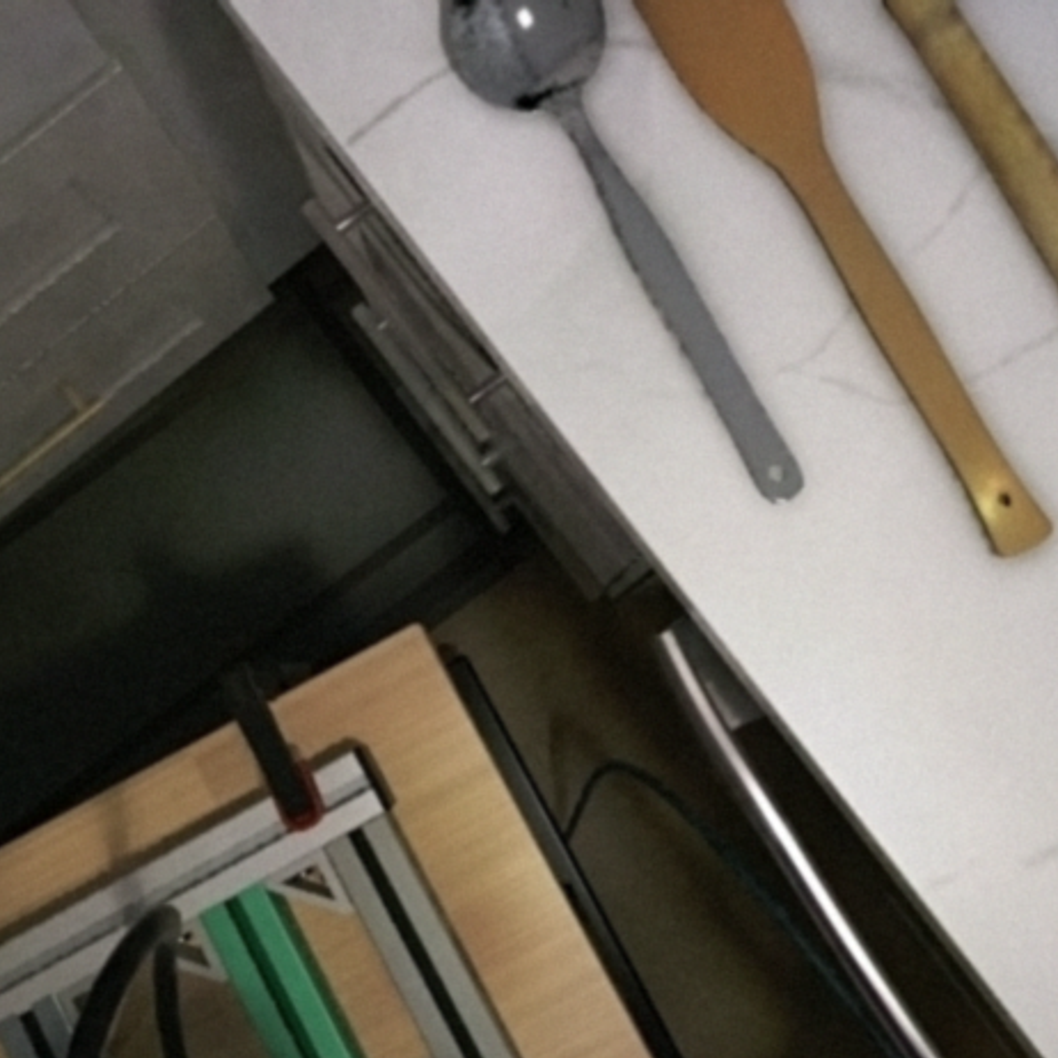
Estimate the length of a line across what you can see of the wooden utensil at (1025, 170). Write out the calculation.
Actual size ≈ 2.7 cm
Edges: (998, 188), (1054, 153)
Size in pixels = √((1054 - 998)² + (188 - 153)²) = 66 px
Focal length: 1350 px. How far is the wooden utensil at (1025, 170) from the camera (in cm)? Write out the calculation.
Depth = focal length × actual size / size in pixels = 1350 × 2.7 / 66 = 55.2 cm
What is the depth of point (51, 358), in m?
1.141
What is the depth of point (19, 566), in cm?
150.8
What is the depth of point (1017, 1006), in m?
0.548
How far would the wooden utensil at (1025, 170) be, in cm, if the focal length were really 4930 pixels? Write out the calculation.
Depth = focal length × actual size / size in pixels = 4930 × 2.7 / 66 = 201.7 cm
